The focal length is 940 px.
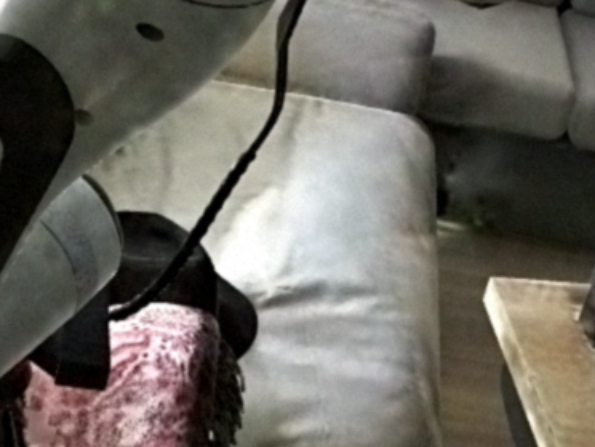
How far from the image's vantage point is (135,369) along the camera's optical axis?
917mm

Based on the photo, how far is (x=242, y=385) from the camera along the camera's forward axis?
3.374 feet

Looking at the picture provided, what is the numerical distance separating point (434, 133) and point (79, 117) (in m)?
1.846

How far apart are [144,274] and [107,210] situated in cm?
54.7

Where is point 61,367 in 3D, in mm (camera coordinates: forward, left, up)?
(654, 162, -99)

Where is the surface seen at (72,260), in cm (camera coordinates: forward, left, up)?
(56.5, 13.3, -2.2)

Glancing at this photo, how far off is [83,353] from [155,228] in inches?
21.95

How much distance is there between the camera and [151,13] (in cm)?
39.4

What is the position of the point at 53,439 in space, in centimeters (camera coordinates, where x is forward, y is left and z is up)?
(89.9, 23.0, -20.5)

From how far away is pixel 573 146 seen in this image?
217.3 centimetres

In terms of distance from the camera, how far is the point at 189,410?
0.915 metres

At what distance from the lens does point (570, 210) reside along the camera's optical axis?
88.73 inches

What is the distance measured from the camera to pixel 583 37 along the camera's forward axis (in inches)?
93.91

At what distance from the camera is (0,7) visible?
0.415 metres

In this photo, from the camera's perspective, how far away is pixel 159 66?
0.412 m

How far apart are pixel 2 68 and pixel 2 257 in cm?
9.8

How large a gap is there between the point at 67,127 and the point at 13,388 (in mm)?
347
